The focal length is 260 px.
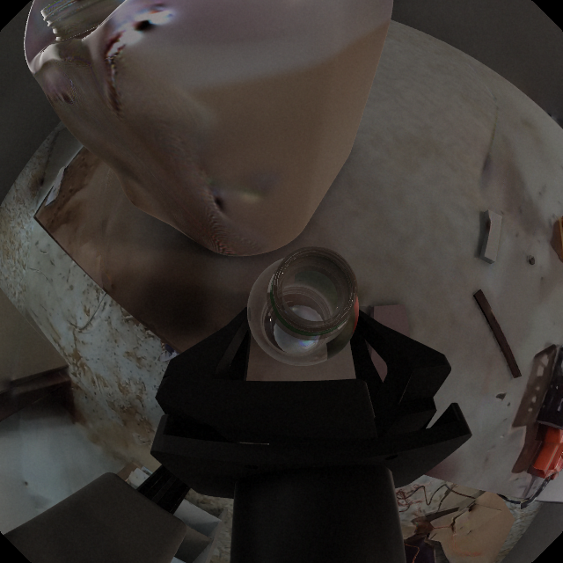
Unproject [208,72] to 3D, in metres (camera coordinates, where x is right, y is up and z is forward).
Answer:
(-0.029, 0.082, 0.076)

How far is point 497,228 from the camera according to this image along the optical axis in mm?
309

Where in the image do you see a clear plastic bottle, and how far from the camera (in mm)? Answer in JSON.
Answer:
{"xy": [317, 313], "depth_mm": 263}

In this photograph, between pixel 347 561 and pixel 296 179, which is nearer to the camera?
pixel 347 561

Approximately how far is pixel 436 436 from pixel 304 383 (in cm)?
4.6

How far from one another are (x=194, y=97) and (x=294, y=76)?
0.148ft

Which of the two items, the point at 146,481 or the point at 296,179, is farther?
the point at 146,481

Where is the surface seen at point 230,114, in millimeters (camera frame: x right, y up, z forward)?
(-24, 77, 101)

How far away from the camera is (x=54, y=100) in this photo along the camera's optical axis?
10.2cm

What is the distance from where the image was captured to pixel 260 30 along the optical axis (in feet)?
0.209

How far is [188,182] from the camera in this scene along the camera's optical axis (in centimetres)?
14.1

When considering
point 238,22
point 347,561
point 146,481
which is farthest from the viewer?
point 146,481

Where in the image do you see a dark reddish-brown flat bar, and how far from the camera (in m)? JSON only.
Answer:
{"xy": [511, 366], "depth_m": 0.270}

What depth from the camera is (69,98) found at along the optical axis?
0.296 feet

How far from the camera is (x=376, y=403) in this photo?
10.9cm

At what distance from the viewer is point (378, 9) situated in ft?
0.325

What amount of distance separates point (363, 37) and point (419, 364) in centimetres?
19.0

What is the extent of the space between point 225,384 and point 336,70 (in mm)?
160

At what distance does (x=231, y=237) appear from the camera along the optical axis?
0.793 feet

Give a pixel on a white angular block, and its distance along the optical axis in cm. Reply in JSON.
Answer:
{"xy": [492, 250], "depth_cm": 30.1}
